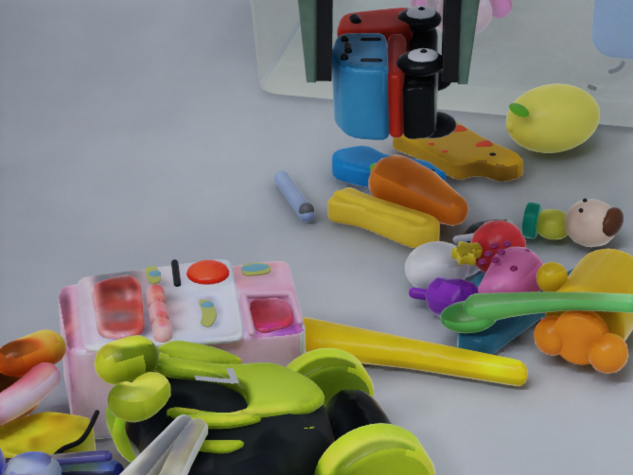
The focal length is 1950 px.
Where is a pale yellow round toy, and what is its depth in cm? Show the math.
Location: (536, 129)
Edges: (506, 118), (599, 118)
Span in pixels = 599 - 506 = 93 px
Actual span ≈ 5.6 cm
Distance from the camera = focal length * actual span / span in pixels = 1950 * 5.6 / 93 = 117.4 cm
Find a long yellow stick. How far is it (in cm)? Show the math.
Location: (416, 359)
Edges: (411, 368), (416, 339)
Span in pixels = sqrt((416 - 411)^2 + (368 - 339)^2) = 29 px
Actual span ≈ 1.5 cm
Distance from the camera = focal length * actual span / span in pixels = 1950 * 1.5 / 29 = 100.9 cm
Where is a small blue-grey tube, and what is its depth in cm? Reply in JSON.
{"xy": [293, 193], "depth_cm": 111.0}
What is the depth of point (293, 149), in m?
1.18
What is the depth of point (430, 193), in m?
1.08
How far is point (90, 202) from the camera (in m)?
1.12
